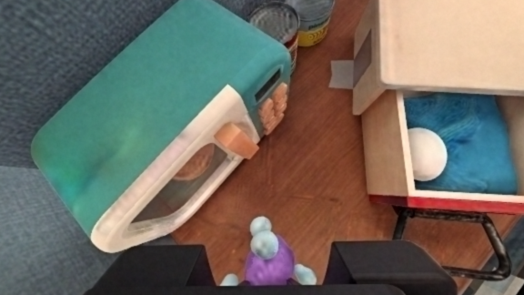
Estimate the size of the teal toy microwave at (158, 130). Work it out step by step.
Physical size ≈ 19.0 cm
Edge pixels: (71, 214), (263, 31)
Size in the image = √((263 − 71)² + (214 − 31)²) = 265 px
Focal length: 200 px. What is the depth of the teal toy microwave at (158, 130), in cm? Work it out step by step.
Depth = focal length × physical size ÷ size in the image = 200 × 19.0 ÷ 265 = 14.3 cm
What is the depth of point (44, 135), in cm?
15.4
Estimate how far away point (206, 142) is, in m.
0.164
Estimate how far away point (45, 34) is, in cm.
14.0
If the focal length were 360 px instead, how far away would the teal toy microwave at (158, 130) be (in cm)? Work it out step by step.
Depth = focal length × physical size ÷ size in the image = 360 × 19.0 ÷ 265 = 25.8 cm
